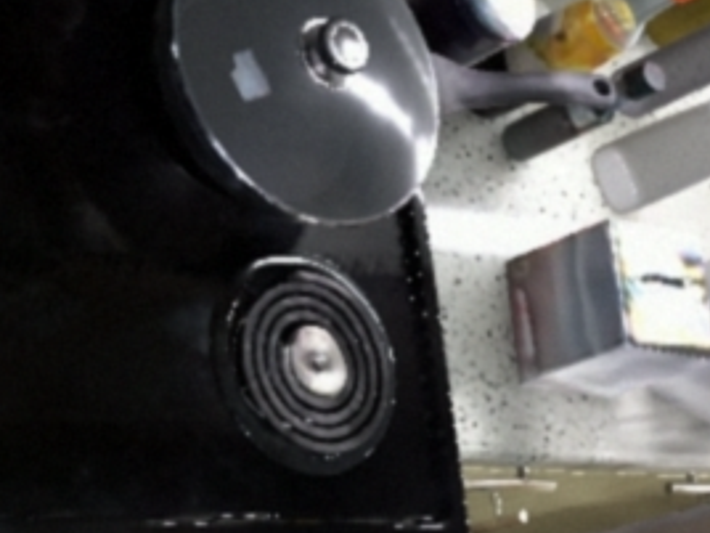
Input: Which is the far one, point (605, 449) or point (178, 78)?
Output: It would be point (605, 449).
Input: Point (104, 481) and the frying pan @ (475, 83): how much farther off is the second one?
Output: Close to 0.26m.
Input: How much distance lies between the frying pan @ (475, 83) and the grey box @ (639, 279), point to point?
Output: Close to 0.23m.
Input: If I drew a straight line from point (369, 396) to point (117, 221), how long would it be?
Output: Somewhere around 0.25m.
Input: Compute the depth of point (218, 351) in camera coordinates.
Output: Estimated at 1.59m.
